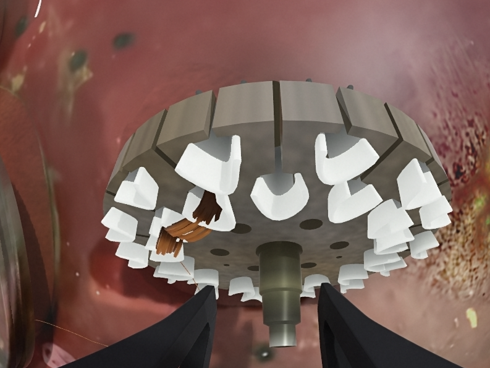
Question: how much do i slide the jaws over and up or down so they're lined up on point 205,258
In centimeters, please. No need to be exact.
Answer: left: 3, up: 0

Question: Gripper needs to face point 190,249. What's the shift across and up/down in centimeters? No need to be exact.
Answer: left: 3, up: 1

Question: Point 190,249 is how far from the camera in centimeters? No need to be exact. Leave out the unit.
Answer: 11

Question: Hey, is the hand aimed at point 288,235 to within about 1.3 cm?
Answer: no

